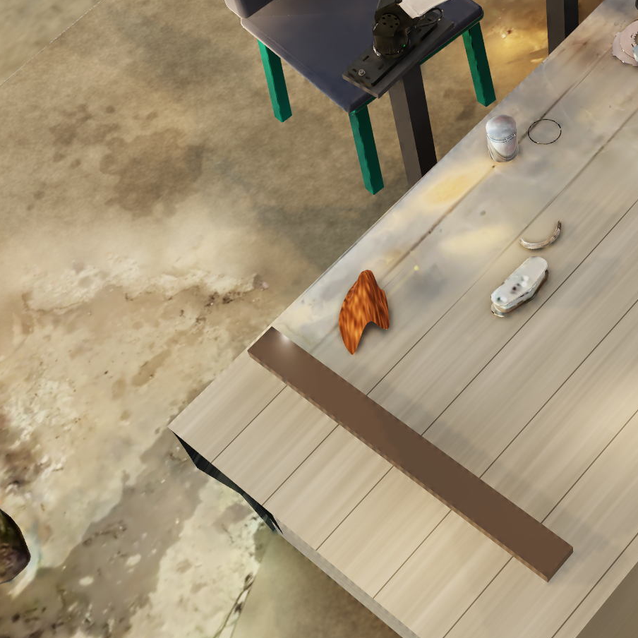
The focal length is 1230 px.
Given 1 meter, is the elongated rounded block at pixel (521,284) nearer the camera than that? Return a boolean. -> false
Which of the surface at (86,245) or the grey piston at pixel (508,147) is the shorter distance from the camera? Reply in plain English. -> The grey piston at pixel (508,147) is nearer.
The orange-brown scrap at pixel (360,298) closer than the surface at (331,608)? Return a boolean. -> true
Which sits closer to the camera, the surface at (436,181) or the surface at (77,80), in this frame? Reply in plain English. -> The surface at (436,181), by the look of it.
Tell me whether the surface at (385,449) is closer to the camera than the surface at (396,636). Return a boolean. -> true
